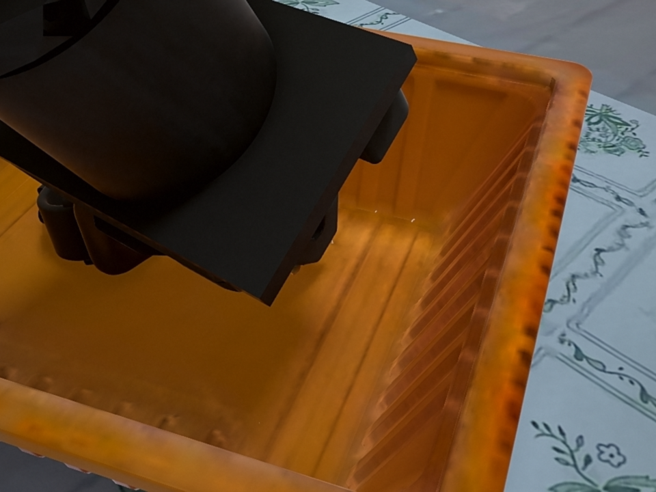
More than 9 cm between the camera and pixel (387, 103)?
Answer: Yes.
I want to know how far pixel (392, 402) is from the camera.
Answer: 23.9 cm.
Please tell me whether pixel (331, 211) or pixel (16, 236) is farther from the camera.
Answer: Pixel (16, 236).
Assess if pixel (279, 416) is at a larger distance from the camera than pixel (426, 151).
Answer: No.
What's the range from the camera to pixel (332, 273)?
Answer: 29.6 cm.
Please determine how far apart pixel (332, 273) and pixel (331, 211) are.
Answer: 3.6 cm.
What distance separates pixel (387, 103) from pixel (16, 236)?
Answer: 18.6 cm.
